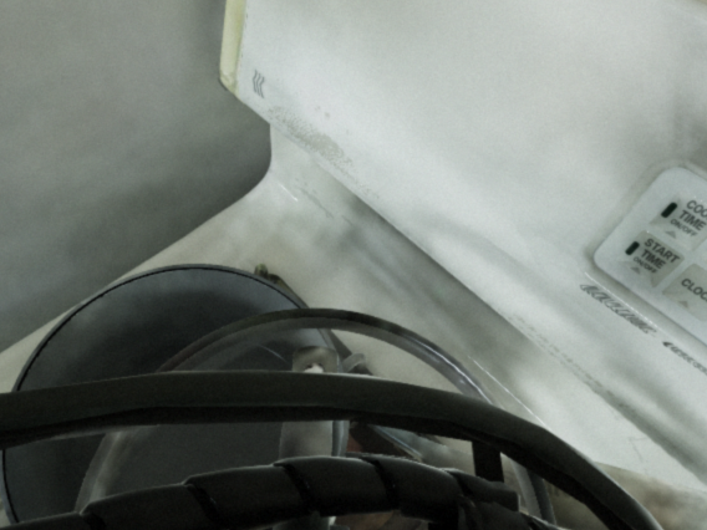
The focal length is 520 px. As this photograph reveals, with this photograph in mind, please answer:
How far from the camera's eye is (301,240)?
0.44 meters

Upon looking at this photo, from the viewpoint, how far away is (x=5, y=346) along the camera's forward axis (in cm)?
40.9

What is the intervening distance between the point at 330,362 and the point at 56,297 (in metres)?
0.33

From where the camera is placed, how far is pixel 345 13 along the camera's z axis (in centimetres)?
26.2

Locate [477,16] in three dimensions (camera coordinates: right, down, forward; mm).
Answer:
(50, -101, 218)

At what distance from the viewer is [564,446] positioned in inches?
3.53

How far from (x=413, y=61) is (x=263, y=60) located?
11.3cm

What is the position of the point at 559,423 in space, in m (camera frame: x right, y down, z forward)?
(0.134, 0.105, 0.353)

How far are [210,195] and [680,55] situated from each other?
0.38 metres

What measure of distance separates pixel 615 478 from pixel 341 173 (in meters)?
0.20

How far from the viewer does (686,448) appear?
9.07 inches

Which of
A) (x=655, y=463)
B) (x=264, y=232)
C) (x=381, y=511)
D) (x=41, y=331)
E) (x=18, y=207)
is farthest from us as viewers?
(x=264, y=232)

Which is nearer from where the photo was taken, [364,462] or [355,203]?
[364,462]

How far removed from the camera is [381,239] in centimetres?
39.7

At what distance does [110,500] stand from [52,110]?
0.31m

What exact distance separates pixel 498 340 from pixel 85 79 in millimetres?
317

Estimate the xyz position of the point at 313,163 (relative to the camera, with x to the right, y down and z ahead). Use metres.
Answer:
(-0.033, -0.080, 0.411)

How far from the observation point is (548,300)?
0.25 meters

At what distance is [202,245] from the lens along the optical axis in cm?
42.6

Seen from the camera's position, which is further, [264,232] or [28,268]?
[264,232]

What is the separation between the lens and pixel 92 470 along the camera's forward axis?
0.584 feet

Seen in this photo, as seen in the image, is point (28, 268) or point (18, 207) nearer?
point (18, 207)

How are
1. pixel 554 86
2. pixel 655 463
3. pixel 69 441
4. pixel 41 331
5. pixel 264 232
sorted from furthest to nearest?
pixel 264 232 → pixel 41 331 → pixel 655 463 → pixel 69 441 → pixel 554 86
